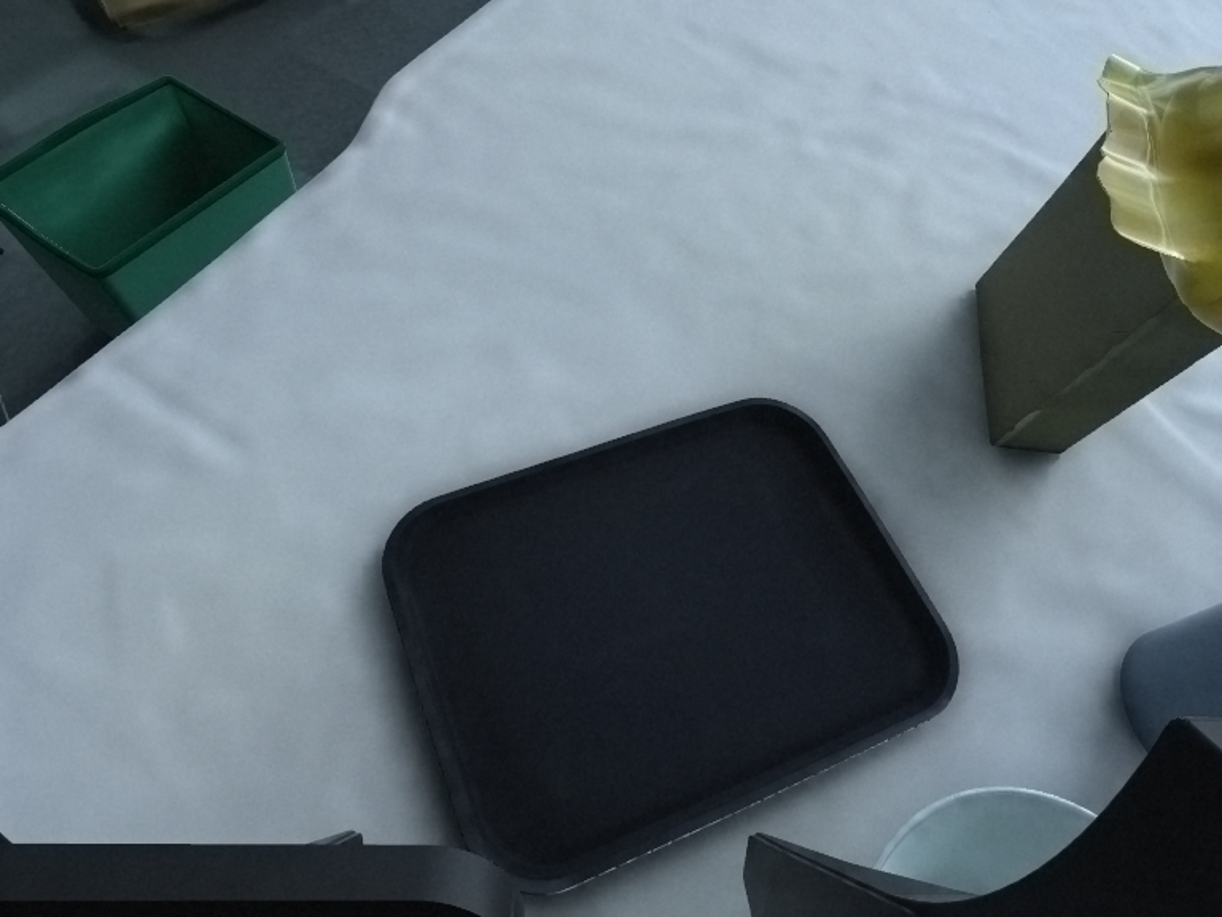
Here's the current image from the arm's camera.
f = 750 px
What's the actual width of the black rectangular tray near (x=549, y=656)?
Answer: around 0.207 metres
